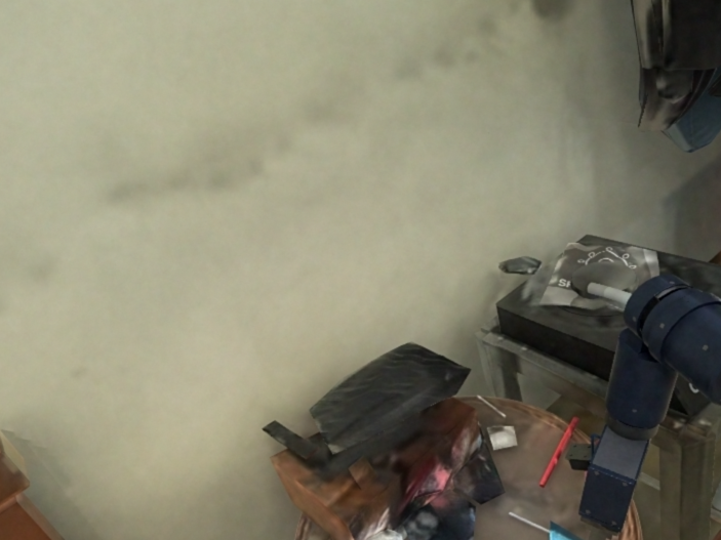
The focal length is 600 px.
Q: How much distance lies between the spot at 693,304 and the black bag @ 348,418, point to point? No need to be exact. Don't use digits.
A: fifty centimetres
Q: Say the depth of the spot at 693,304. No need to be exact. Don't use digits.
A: fifty centimetres
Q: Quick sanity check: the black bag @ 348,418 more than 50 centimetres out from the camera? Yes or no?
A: yes
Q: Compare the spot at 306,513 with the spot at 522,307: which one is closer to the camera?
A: the spot at 306,513
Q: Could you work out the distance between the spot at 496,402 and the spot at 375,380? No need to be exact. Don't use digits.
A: thirty centimetres
